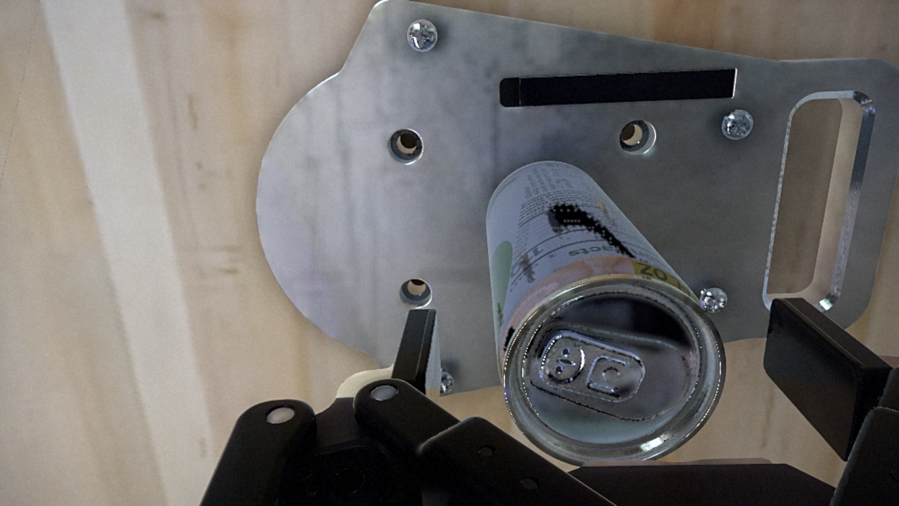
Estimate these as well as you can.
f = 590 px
planar TCP move to the surface at (795, 97) ... 98 millimetres to the right and 51 millimetres up
the surface at (795, 97) ahead of fingertips along the approach axis ... 103 millimetres
required vertical TCP shift to the surface at (859, 315), wrist frame ... 48 millimetres down
the surface at (859, 315) along-axis offset from the fingertips ... 104 millimetres
the surface at (268, 111) lateral displacement from the fingertips ... 130 millimetres to the left
the surface at (859, 315) left/right from fingers ... 146 millimetres to the right
